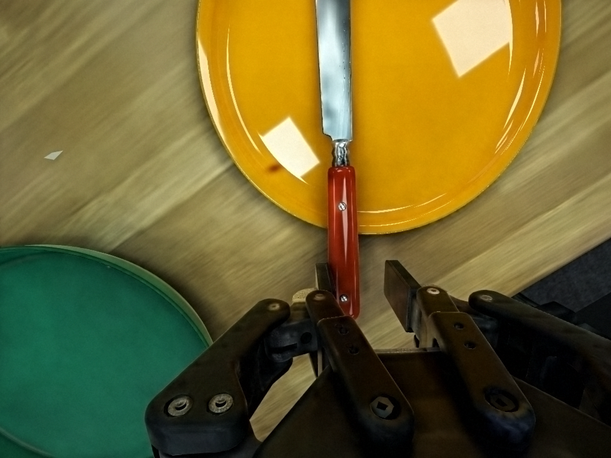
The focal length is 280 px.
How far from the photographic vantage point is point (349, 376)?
0.224ft

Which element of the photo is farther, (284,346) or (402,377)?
(284,346)

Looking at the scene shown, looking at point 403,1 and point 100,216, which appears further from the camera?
point 100,216

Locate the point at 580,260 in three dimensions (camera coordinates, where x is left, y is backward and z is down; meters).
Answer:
(-0.963, -0.988, 0.110)

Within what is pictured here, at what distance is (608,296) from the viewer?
40.58 inches

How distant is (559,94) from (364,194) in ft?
0.397

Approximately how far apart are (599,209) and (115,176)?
0.290 m

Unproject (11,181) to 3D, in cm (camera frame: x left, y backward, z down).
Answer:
(16.2, -15.6, -2.6)

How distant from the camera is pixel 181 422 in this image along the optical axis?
6.3 cm

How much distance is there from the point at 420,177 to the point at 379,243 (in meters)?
0.045

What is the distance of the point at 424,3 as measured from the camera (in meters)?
0.140

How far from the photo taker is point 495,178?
15.5 cm

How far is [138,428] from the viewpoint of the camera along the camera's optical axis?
19.9 cm

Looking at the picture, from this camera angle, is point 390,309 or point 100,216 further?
point 390,309

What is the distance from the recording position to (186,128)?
0.501 feet

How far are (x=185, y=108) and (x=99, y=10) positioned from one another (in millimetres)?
57

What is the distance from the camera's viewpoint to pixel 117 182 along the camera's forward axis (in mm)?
158

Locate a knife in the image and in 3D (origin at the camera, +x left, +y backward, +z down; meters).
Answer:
(339, 87), at (-0.017, -0.139, -0.070)
